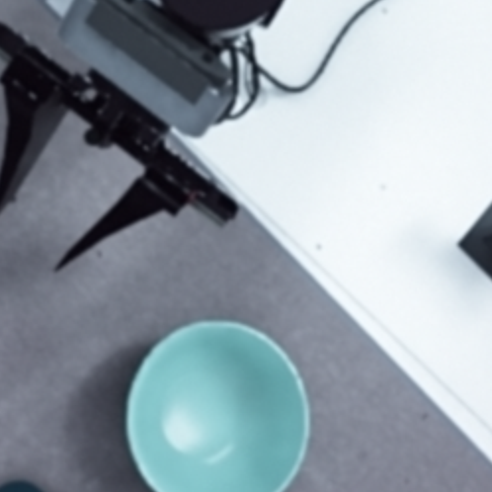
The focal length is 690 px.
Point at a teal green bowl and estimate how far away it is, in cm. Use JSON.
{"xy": [242, 425], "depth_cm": 48.8}
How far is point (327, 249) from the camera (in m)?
0.55
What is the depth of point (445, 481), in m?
0.52
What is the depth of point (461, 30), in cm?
63.4
